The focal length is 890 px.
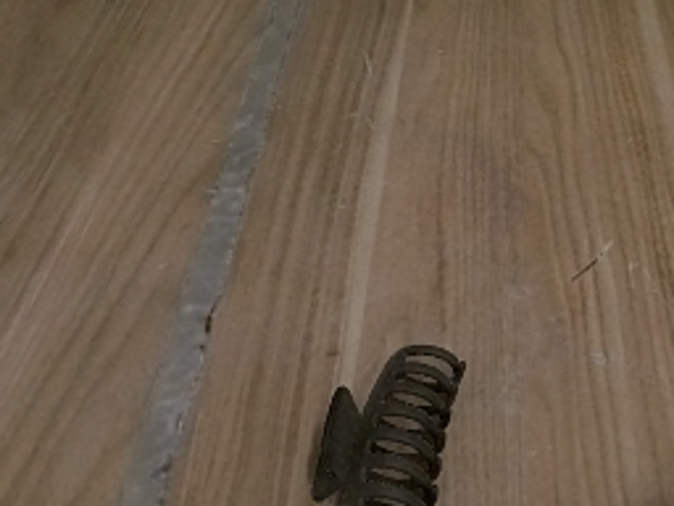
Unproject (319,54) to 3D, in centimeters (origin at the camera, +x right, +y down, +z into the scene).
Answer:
(-1.2, -13.8, 61.5)

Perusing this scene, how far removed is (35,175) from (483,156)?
0.270m

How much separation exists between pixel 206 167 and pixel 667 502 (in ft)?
1.032

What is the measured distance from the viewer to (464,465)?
15.06 inches

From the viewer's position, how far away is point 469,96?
570 millimetres

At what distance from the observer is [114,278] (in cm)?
47.6

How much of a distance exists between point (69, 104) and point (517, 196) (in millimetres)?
301

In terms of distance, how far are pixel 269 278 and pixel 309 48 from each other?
0.219 metres

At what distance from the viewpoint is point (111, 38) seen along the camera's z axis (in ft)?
2.122

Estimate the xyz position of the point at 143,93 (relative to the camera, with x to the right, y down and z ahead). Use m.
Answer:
(-0.129, -0.106, 0.595)

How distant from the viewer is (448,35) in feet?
2.039

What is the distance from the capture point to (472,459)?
0.384 meters

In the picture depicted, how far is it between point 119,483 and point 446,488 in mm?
140

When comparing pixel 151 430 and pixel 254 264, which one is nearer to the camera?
pixel 151 430

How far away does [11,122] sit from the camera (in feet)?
1.906

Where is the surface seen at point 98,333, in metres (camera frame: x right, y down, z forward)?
(-0.119, 0.040, 0.449)

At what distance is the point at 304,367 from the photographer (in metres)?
0.425

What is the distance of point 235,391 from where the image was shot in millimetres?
418

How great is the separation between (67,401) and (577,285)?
0.840ft
